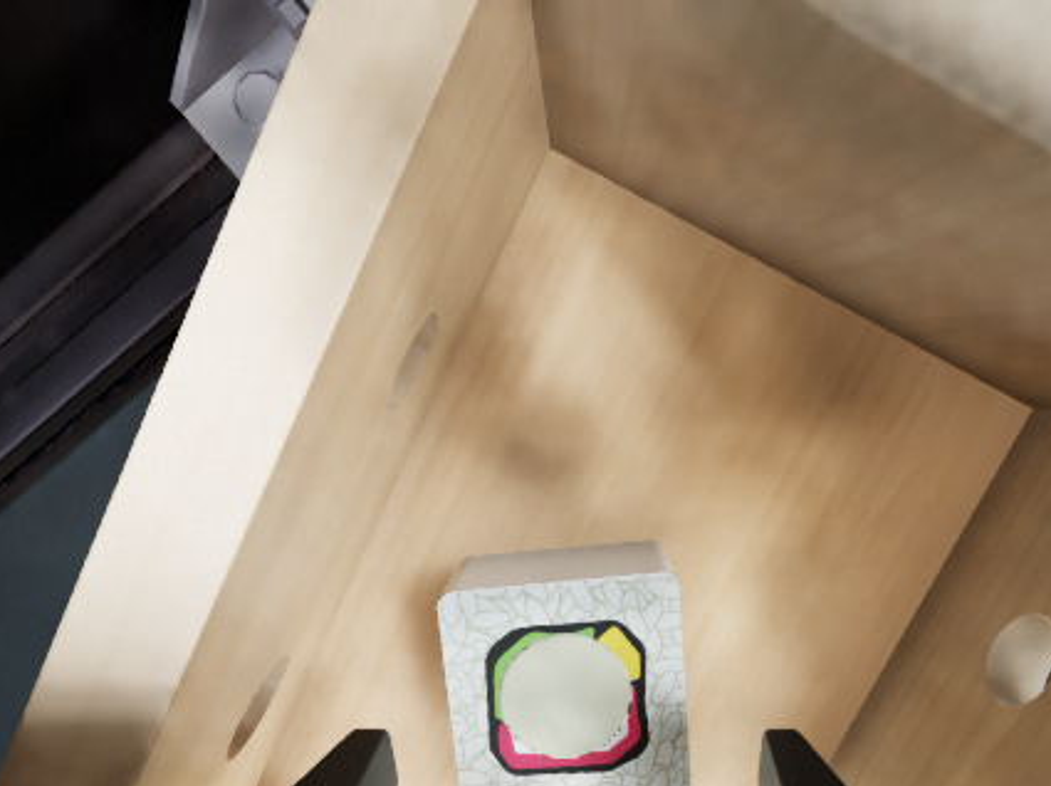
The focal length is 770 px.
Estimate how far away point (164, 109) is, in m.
0.13
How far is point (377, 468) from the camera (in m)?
0.11
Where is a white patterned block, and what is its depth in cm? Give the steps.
Pixel: (532, 661)
Opposite edges: (447, 690), (684, 667)
Size in the image = sqrt((684 - 447)^2 + (690 - 667)^2) = 238 px
True size ≈ 3.6 cm
Distance from the camera = focal length * true size / size in the image = 770 * 3.6 / 238 = 11.6 cm
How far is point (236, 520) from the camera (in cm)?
6.3
